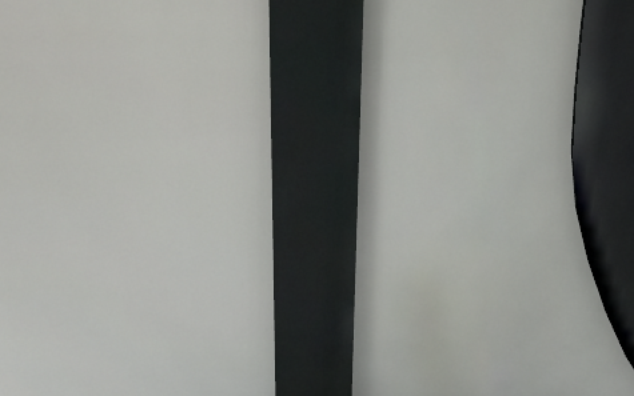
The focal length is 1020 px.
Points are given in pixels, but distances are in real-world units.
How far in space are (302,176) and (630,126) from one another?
0.099ft

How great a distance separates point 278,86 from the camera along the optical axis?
9.0cm

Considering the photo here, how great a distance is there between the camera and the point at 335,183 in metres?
0.094

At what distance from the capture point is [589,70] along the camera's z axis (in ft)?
0.290

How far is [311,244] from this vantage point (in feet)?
0.321

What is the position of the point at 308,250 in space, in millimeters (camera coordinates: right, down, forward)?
(-1, 5, 98)

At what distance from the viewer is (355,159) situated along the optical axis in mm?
93

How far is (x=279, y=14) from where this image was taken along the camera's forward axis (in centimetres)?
8.7

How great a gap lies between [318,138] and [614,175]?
28mm

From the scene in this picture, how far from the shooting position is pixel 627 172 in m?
0.093

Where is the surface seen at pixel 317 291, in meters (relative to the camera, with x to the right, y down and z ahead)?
(0.000, 0.009, 0.100)

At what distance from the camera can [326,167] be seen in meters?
0.094
